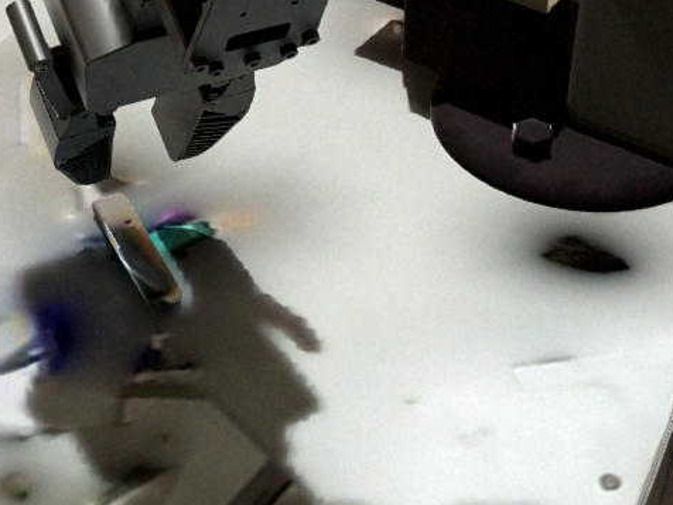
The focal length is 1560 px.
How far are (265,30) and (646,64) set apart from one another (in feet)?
0.86

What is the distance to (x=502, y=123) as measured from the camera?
73.3 centimetres

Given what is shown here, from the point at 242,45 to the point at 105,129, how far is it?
0.13m

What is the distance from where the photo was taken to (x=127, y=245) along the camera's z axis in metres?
0.67

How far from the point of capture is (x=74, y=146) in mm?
589

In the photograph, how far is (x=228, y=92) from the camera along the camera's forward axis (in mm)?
596

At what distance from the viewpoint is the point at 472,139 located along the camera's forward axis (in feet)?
2.37

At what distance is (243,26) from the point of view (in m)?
0.45

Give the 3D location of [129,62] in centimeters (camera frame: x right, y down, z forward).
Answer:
(-6.6, -6.0, 50.6)

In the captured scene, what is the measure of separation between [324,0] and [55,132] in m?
0.16

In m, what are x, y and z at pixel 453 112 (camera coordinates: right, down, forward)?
(0.055, -0.066, 0.739)

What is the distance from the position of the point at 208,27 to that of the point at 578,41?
295 mm

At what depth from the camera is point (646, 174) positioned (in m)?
0.70

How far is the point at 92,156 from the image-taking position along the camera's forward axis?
0.61 metres

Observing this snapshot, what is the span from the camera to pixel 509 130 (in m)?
0.73

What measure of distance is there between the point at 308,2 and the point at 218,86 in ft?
0.45

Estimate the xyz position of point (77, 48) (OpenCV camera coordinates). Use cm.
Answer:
(-8.2, -6.4, 50.0)

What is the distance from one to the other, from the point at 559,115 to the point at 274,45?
0.28 meters
